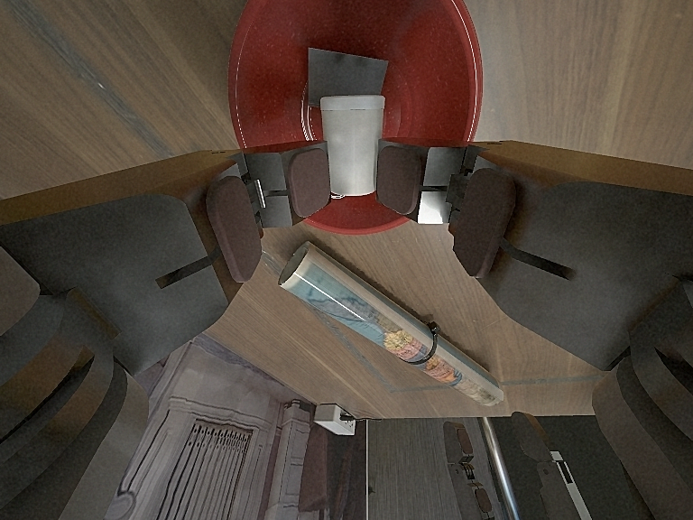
1. What is the distance between the camera and the spot at pixel (120, 25)? Answer in mm.
168
2. At what distance from the camera does the rolled map at (379, 322) appear? Answer in mm.
284
3. Depth of the small white bottle at (347, 173) from the viewer? Answer in mm.
125
